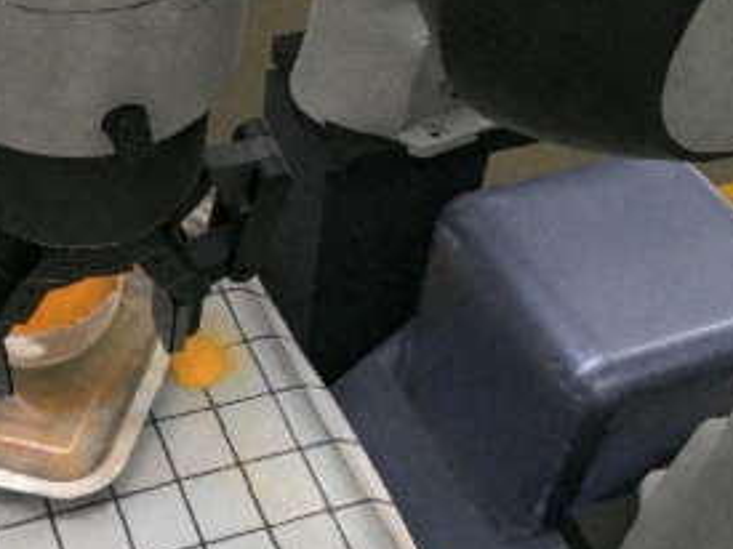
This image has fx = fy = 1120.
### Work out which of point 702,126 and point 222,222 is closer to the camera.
Point 702,126 is nearer the lens.

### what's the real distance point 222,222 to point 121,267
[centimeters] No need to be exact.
My estimate is 5 centimetres.

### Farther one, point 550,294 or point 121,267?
Point 550,294 is further.

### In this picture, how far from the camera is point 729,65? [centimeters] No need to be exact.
Somewhere near 18 centimetres.

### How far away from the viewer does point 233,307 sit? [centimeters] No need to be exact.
Maybe 75 centimetres.

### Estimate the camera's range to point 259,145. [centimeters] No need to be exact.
About 37 centimetres from the camera.

